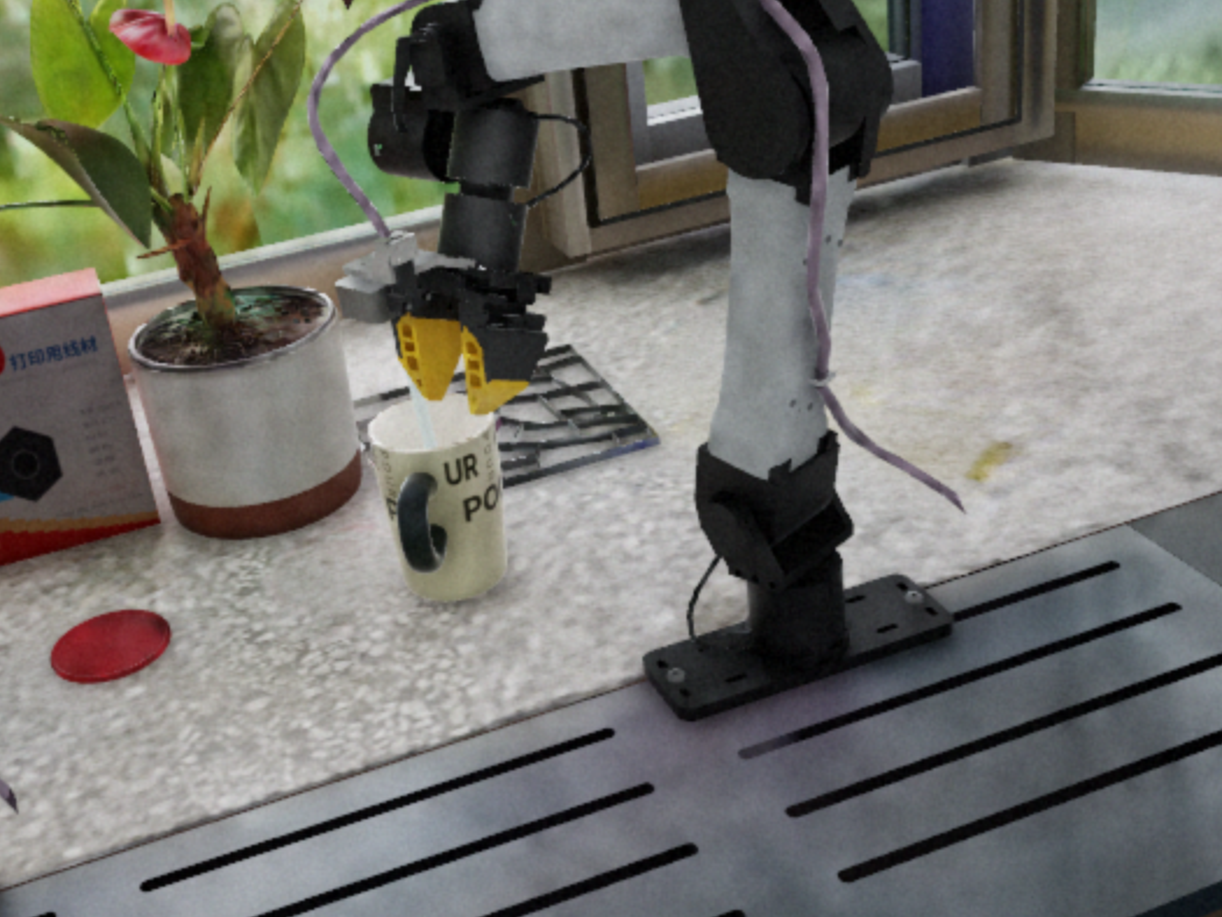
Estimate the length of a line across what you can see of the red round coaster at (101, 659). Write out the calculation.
Real size ~ 8.7 cm
Opposite edges: (51, 666), (169, 626)
Size in the image = sqrt((169 - 51)**2 + (666 - 626)**2) = 125 px
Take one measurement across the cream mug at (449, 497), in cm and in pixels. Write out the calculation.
Real size ~ 8.5 cm
Opposite edges: (384, 506), (502, 490)
Size in the image = sqrt((502 - 384)**2 + (506 - 490)**2) = 119 px
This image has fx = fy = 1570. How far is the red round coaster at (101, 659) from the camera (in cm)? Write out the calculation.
Depth = focal length * real size / size in the image = 1570 * 8.7 / 125 = 109.3 cm
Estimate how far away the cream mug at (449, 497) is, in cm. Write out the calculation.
Depth = focal length * real size / size in the image = 1570 * 8.5 / 119 = 112.1 cm
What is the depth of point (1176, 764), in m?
0.89
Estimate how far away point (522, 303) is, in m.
1.04
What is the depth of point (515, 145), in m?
1.03
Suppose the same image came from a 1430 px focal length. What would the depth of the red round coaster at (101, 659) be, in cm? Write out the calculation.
Depth = focal length * real size / size in the image = 1430 * 8.7 / 125 = 99.5 cm
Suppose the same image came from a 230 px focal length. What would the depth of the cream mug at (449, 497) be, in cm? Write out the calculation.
Depth = focal length * real size / size in the image = 230 * 8.5 / 119 = 16.4 cm
